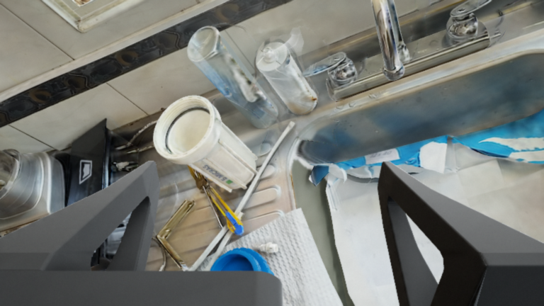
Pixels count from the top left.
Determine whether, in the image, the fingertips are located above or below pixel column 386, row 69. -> below
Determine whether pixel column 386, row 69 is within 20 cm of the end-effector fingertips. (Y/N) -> N
